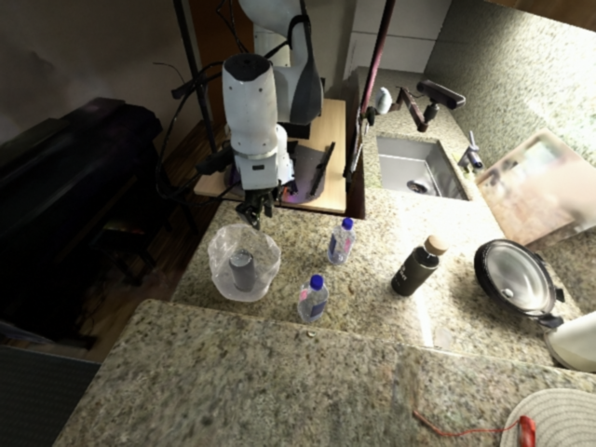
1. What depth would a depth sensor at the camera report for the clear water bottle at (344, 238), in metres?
0.677 m
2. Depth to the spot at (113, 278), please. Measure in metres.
1.671 m
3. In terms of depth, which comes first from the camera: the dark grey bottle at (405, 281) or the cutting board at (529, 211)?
The dark grey bottle
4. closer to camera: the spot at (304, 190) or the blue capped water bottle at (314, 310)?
The blue capped water bottle at (314, 310)
